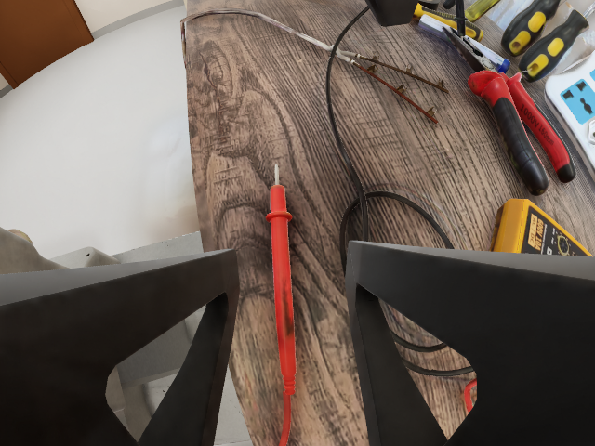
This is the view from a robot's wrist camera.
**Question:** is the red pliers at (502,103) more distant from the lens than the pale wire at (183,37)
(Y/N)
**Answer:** N

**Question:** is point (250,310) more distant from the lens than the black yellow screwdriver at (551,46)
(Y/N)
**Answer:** N

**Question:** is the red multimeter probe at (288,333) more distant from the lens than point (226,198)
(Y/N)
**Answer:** N

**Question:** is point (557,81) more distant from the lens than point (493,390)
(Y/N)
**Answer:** Y

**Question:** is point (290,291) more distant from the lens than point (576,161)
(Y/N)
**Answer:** N

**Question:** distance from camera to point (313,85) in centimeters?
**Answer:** 16.7 cm

